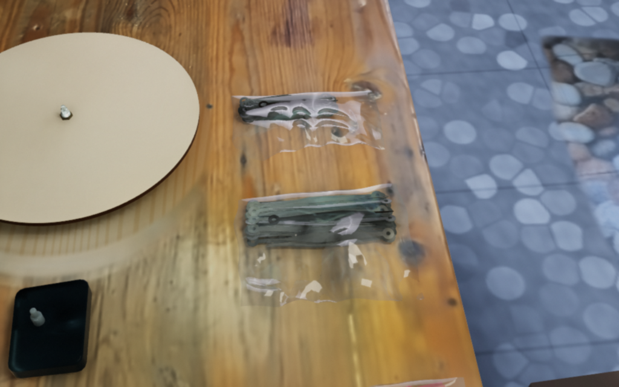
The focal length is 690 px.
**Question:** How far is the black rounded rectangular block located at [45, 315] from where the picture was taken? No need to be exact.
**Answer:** about 45 centimeters

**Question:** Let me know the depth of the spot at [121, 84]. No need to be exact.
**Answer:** about 57 centimeters

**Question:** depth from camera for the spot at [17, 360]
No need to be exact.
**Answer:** about 43 centimeters

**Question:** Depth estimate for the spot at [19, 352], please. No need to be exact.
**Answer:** about 43 centimeters

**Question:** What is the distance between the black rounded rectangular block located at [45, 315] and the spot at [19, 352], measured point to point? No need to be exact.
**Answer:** about 3 centimeters

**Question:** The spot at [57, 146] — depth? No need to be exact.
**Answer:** about 53 centimeters

